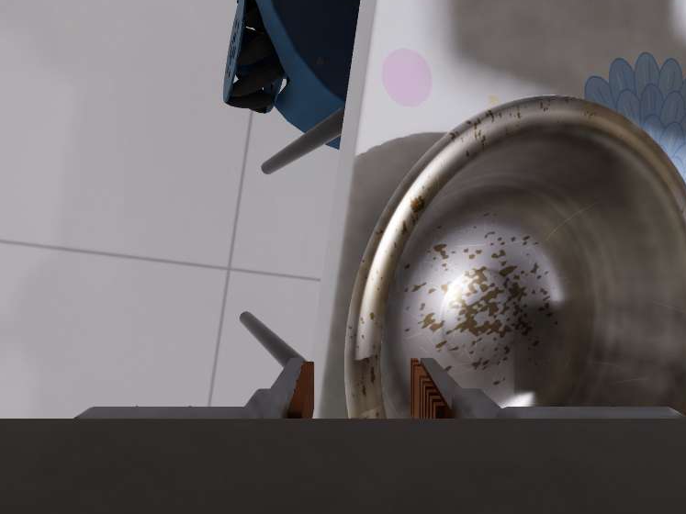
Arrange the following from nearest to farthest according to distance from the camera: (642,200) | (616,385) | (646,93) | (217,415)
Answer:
(217,415), (642,200), (616,385), (646,93)

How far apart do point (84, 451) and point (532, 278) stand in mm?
226

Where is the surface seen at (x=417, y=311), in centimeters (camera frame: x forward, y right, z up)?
(20.7, 3.4, -2.5)

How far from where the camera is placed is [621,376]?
224 mm

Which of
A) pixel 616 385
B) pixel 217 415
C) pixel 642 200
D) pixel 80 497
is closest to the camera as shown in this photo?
pixel 80 497

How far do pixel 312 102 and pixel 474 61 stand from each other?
0.568 meters

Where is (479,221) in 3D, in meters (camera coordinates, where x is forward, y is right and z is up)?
(0.217, 0.067, 0.017)

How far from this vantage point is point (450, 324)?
0.212 meters

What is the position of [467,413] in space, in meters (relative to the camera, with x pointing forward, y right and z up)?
(0.081, 0.023, -0.028)

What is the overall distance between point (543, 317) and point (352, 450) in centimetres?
22.0

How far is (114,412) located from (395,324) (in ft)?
0.489

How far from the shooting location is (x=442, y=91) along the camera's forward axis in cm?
20.9

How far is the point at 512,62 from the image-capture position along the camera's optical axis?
22.4 cm

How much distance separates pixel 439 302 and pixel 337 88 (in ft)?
1.829

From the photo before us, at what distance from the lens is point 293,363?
0.413 feet

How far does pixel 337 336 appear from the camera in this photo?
19.4 centimetres

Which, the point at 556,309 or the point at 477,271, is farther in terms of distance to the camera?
the point at 556,309

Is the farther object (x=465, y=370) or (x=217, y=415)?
(x=465, y=370)

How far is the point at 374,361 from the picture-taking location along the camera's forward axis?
14.1 centimetres

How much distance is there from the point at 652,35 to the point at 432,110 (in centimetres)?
16.3

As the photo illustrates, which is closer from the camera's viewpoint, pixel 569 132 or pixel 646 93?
pixel 569 132

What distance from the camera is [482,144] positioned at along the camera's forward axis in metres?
0.154

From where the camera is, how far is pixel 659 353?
215mm
